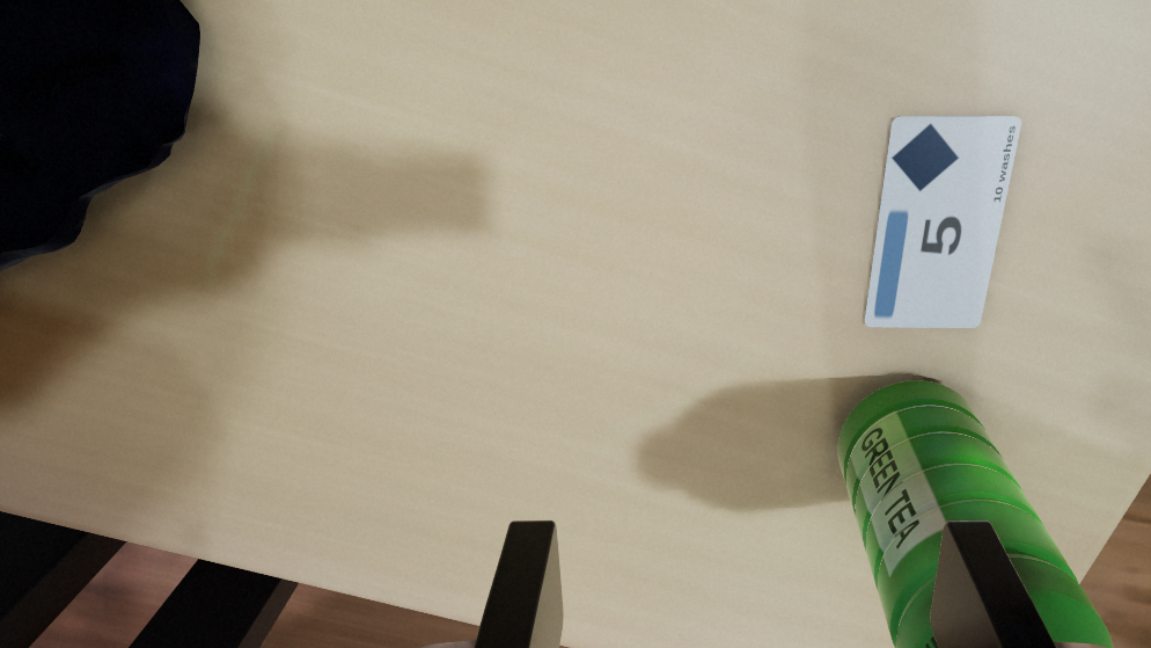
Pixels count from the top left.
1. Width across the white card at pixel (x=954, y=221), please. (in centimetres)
4.9 centimetres
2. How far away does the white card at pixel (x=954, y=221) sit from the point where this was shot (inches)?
14.2 inches
